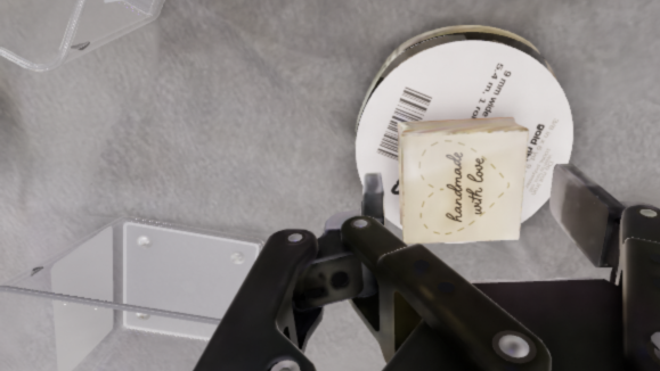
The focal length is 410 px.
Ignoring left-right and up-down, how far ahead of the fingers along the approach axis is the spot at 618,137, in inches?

2 in

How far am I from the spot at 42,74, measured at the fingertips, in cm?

21 cm

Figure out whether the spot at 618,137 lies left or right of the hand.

right

